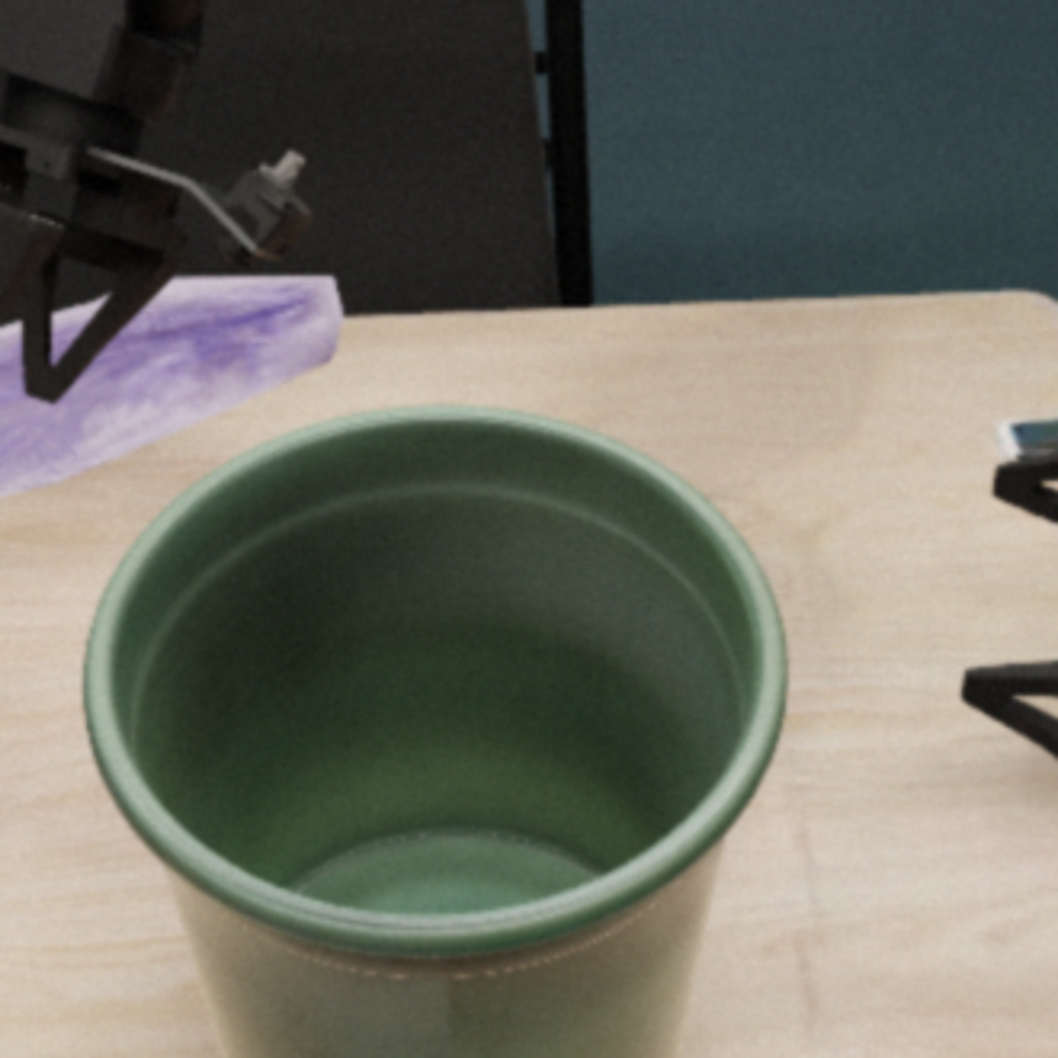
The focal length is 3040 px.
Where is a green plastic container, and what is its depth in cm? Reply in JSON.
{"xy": [466, 742], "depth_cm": 110.9}
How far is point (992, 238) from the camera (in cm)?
233.6
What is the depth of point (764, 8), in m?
2.504
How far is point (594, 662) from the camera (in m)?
1.061
